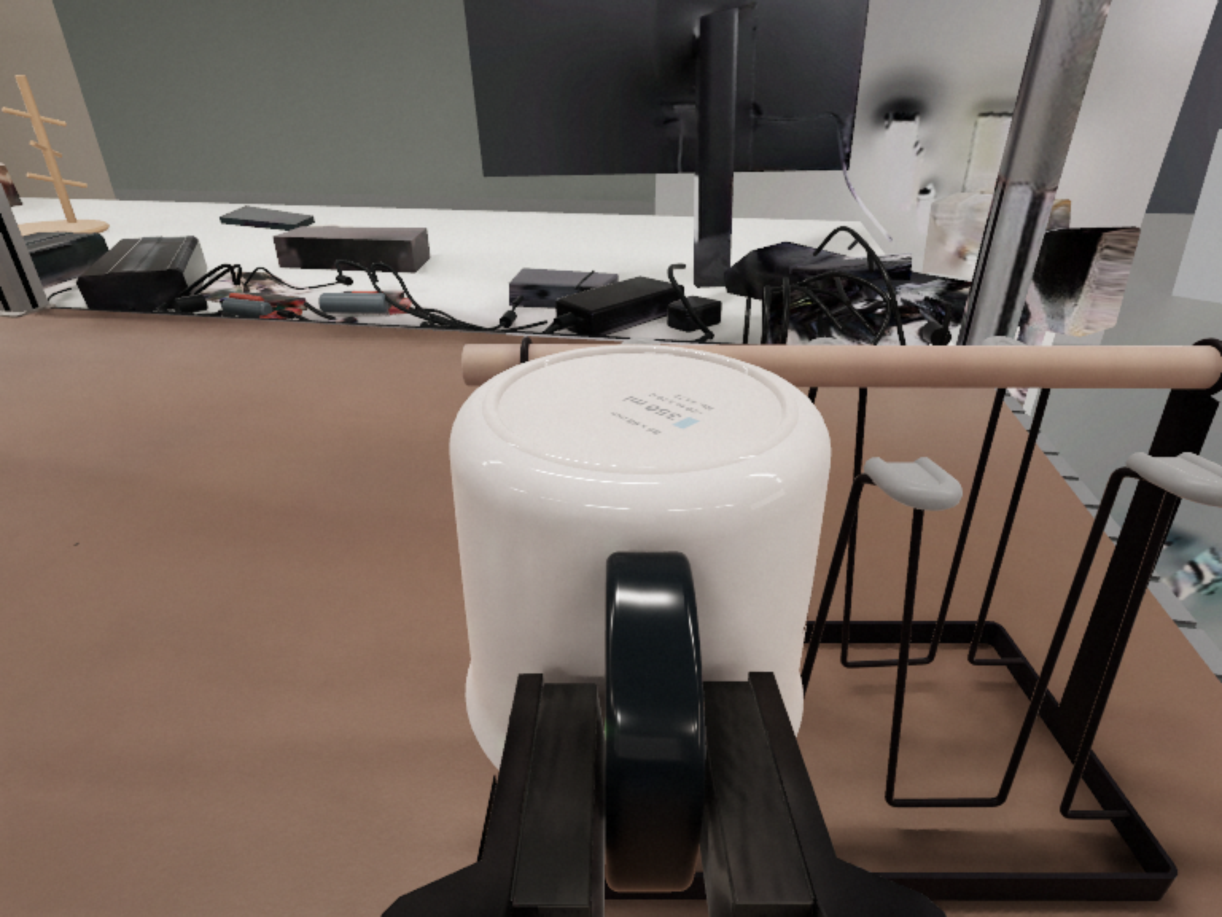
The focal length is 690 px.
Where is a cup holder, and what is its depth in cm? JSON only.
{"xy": [1198, 483], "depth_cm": 17.8}
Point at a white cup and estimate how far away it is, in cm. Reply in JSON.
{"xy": [586, 572], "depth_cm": 13.1}
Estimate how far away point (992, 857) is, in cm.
25.8
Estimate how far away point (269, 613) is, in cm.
37.9
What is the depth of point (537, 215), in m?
1.638
